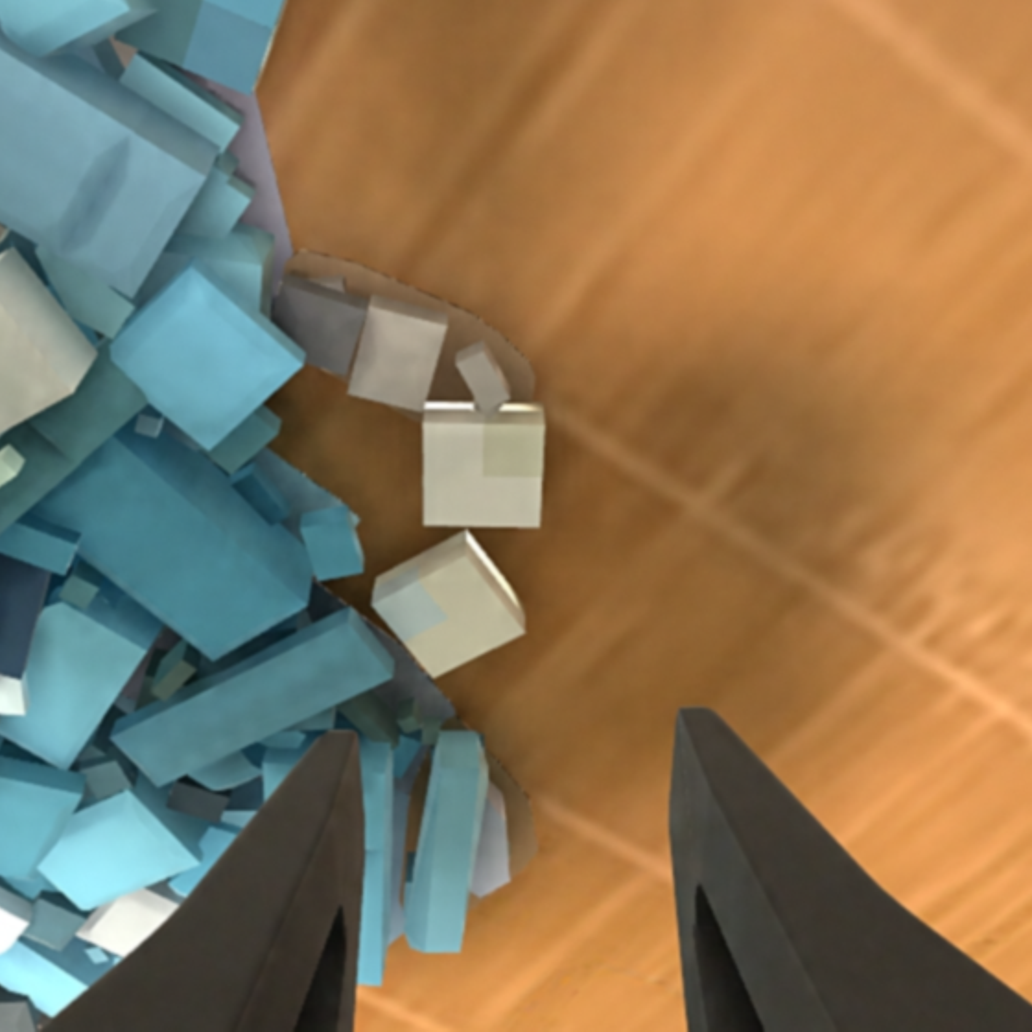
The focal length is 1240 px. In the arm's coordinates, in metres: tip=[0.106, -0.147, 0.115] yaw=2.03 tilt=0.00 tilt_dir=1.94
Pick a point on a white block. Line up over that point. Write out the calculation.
White block: pixel (461, 491)
Spot straight below the gripper: (510, 480)
Gap right in the image ≈ -0.006 m
Gap up in the image ≈ -0.001 m
Image right, in the arm's axes = (cos(yaw), sin(yaw)) = (cos(2.03), sin(2.03)) = (-0.443, 0.896)
Image up, in the arm's axes = (-sin(yaw), cos(yaw)) = (-0.896, -0.443)
Move = gap right × image right + gap up × image up = -0.006 × (-0.443, 0.896) + (-0.001) × (-0.896, -0.443) = (0.004, -0.005) m
Target = tip + move = (0.106, -0.147) + (0.004, -0.005) = (0.110, -0.152) m
Distance to move = √(0.004² + (-0.005)²) = 0.006 m
Lined up already (within 0.02 m)? 0.006 < 0.02, so yes
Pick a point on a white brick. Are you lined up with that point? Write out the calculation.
White brick: pixel (11, 371)
Spot straight below the gripper: (510, 480)
Gap right in the image ≈ -0.052 m
Gap up in the image ≈ 0.025 m
Image right, in the arm's axes = (cos(yaw), sin(yaw)) = (cos(2.03), sin(2.03)) = (-0.443, 0.896)
Image up, in the arm's axes = (-sin(yaw), cos(yaw)) = (-0.896, -0.443)
Move = gap right × image right + gap up × image up = -0.052 × (-0.443, 0.896) + 0.025 × (-0.896, -0.443) = (0.001, -0.058) m
Target = tip + move = (0.106, -0.147) + (0.001, -0.058) = (0.107, -0.205) m
Distance to move = √(0.001² + (-0.058)²) = 0.058 m
Lined up (within 0.02 m)? 0.058 ≥ 0.02, so no
